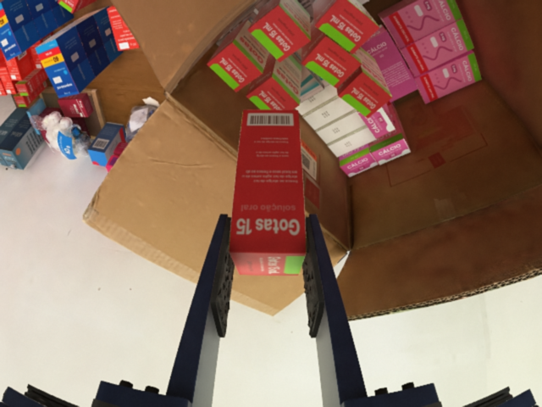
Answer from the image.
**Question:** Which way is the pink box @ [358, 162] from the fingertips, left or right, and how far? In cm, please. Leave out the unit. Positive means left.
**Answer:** -14.2

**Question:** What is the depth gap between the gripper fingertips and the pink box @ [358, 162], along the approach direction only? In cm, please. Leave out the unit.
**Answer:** 28.5

